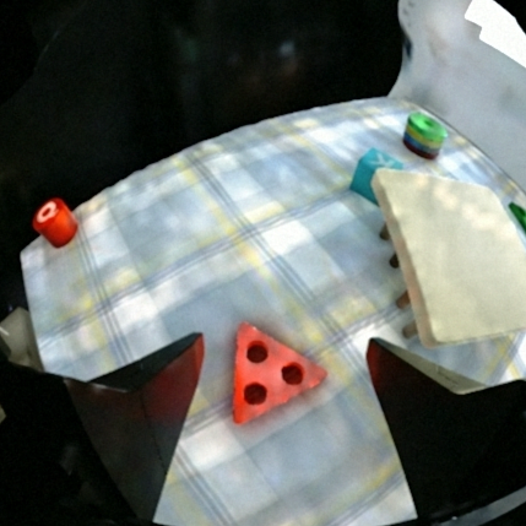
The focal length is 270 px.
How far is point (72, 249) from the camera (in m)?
0.173
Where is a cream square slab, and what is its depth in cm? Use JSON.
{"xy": [448, 243], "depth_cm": 12.3}
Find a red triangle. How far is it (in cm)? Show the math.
Location: (271, 379)
Edges: (239, 424), (285, 346)
Apparent span = √((285 − 239)² + (424 − 346)²) = 91 px
Real span ≈ 4.6 cm
Distance = focal length × real span ÷ apparent span = 270 × 4.6 ÷ 91 = 13.6 cm
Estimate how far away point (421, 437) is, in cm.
6.6
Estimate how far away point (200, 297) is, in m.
0.159
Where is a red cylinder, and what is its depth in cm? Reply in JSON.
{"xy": [50, 220], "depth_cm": 15.1}
